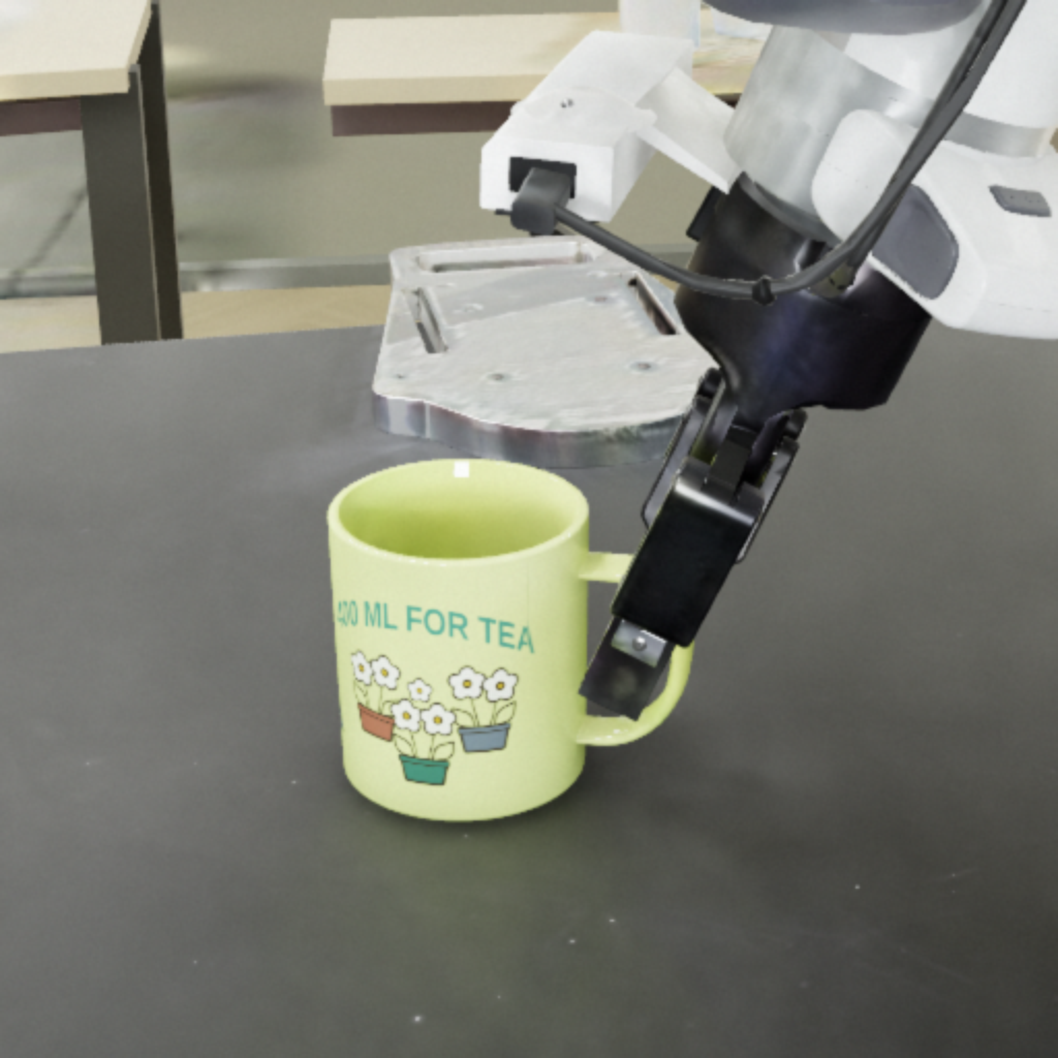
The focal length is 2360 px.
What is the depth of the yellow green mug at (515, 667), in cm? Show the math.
Physical size: about 12.0 cm
Endpoints: (502, 461), (525, 809)
Size in the image = sqrt((525 - 502)^2 + (809 - 461)^2) = 349 px
Depth = focal length * physical size / size in the image = 2360 * 12.0 / 349 = 81.1 cm
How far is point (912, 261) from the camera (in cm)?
64.5
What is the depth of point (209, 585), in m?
0.95
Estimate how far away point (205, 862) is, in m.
0.76
